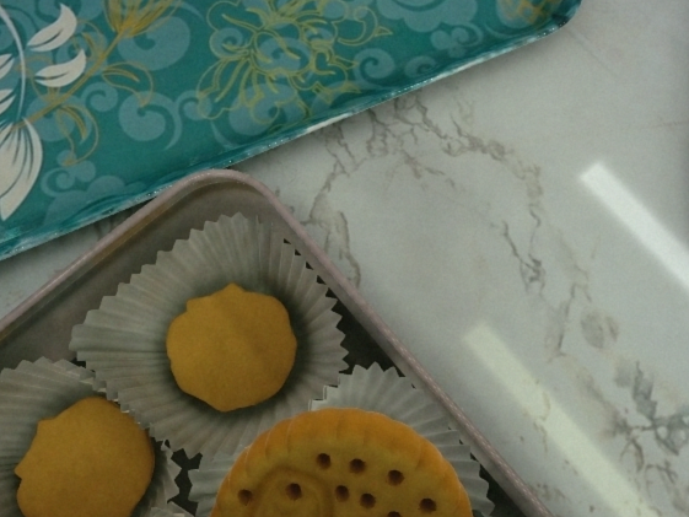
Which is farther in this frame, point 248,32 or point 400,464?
point 248,32

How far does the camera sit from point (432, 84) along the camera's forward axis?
0.21 meters

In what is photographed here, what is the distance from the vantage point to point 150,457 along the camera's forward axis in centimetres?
16.1

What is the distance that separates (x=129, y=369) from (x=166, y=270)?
0.106ft

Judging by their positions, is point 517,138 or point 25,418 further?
point 517,138

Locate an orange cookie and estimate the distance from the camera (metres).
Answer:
(242,369), 0.168 metres

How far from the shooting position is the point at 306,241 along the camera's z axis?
5.25 inches

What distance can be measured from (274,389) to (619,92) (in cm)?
17.7

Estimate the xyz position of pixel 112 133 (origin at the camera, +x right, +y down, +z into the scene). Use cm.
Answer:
(-8.9, -4.8, 20.0)

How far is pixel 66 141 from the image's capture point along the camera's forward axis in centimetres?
19.9

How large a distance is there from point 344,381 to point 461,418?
4.0 cm

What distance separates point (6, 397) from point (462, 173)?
17.0 cm

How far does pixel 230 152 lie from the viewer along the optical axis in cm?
19.1

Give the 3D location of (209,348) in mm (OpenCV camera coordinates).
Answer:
(-44, 29, 170)

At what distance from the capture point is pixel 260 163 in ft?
0.66

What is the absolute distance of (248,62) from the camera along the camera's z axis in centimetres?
20.8

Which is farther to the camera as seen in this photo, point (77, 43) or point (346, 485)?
point (77, 43)

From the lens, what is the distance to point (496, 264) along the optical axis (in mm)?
191
